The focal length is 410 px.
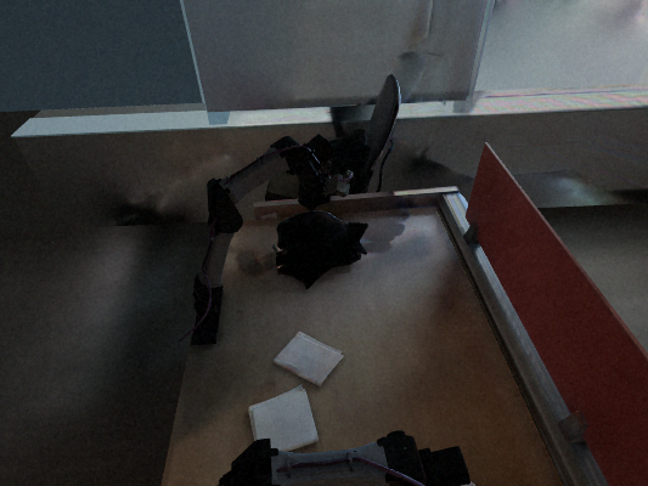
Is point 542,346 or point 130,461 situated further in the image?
point 130,461

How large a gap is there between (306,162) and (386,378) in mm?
636

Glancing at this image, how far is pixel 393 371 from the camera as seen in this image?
1.163 metres

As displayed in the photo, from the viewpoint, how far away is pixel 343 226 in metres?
1.455

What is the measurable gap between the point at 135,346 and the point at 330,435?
57.33 inches

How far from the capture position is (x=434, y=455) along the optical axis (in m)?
0.698

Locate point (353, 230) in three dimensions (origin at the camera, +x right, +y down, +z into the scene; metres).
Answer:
(0.102, -0.045, 1.456)

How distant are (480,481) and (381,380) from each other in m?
0.323

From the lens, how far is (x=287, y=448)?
100.2cm

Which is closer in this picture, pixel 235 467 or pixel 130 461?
pixel 235 467

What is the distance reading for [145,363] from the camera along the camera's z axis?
2029 millimetres

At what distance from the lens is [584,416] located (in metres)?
0.936

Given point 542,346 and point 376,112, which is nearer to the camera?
point 542,346

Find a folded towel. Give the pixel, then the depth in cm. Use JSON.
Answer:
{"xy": [285, 411], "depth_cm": 106.8}

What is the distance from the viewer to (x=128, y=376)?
1.981m

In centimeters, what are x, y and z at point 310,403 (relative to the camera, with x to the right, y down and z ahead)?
(-3.6, 42.8, 109.5)

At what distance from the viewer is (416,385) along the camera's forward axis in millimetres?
1130

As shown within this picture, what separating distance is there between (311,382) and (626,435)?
69.8 cm
